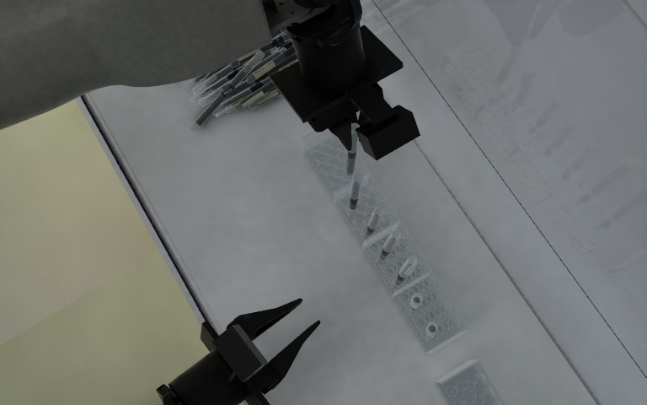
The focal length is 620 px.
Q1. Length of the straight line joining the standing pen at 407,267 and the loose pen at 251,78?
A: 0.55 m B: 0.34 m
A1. B

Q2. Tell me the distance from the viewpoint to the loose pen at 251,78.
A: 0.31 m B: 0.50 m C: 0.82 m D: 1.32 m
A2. C

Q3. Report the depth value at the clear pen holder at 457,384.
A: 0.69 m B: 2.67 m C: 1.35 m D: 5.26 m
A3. A

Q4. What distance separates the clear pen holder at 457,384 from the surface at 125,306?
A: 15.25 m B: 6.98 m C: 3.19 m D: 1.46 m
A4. D

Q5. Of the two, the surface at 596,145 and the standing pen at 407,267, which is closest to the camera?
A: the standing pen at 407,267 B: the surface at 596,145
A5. B

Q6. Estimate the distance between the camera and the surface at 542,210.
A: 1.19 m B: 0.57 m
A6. B

